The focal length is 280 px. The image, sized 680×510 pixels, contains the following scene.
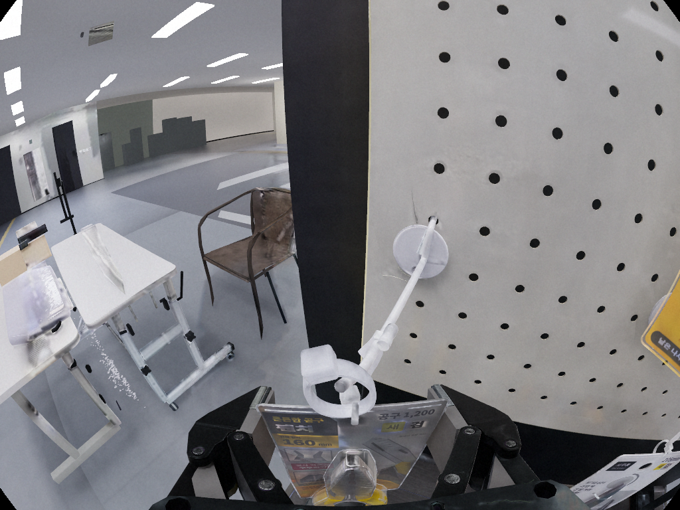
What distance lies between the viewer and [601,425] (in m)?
0.136

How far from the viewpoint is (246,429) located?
0.266 ft

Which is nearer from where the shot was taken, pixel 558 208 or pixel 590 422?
pixel 558 208

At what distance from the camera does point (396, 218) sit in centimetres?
15.9

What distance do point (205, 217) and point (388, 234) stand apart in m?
1.735

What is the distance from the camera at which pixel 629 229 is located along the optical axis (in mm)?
92

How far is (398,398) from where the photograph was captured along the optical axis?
1.125 ft

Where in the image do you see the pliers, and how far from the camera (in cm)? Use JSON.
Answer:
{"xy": [317, 459], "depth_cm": 11.5}

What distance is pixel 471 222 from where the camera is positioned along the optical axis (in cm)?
13.9

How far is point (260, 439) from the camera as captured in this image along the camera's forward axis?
0.286ft

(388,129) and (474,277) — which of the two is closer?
(388,129)

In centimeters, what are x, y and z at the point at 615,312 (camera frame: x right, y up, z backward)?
(16.4, -3.4, -10.9)

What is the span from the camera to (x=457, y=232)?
0.145m

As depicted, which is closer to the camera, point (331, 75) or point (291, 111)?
point (331, 75)

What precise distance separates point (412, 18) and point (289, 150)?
0.166 m

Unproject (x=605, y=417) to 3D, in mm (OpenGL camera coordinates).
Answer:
(219, -134, -132)

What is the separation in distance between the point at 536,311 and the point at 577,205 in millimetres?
67

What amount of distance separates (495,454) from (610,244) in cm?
12.1
